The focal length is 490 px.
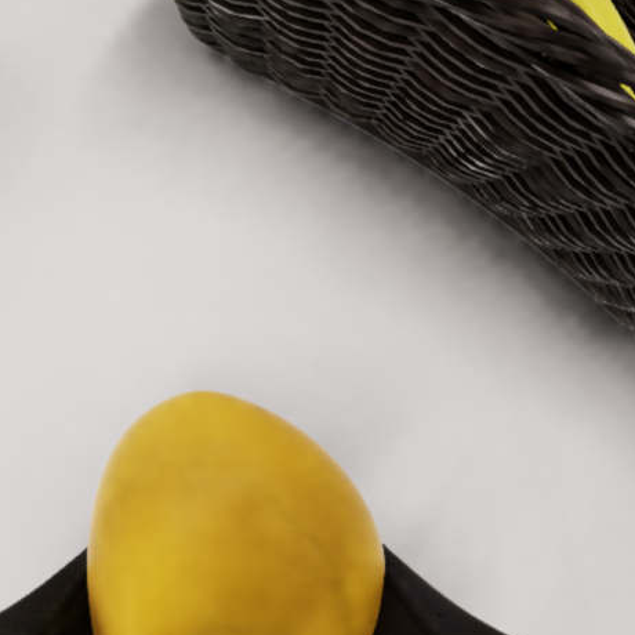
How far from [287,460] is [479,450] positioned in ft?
0.355

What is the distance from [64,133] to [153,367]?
0.088 meters

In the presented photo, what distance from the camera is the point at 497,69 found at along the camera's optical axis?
0.092 metres

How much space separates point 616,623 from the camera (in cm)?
17.4

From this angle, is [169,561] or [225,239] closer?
[169,561]

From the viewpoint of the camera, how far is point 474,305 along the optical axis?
0.552 feet

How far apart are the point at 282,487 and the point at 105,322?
94mm

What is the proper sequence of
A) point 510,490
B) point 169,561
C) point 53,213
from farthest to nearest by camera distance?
1. point 510,490
2. point 53,213
3. point 169,561

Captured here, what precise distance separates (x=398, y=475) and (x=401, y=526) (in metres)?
0.018

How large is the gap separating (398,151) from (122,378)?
121 millimetres

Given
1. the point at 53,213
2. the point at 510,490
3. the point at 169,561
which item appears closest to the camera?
the point at 169,561

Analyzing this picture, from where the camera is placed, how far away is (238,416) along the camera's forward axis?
80 millimetres

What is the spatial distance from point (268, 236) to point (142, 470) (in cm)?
9.8

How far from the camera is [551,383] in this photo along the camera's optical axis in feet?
0.566

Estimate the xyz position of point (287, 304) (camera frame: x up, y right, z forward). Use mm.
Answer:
(4, -9, 154)

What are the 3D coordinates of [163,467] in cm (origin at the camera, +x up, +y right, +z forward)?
(-2.3, -2.4, 7.2)

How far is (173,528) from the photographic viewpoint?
0.225ft

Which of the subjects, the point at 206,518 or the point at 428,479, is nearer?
the point at 206,518

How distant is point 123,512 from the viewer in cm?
7.1

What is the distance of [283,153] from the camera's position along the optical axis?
0.160 metres

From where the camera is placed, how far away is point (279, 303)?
0.154 meters

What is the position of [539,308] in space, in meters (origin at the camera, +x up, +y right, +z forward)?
(0.007, 0.083, 0.174)

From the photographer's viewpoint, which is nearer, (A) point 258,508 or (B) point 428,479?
(A) point 258,508
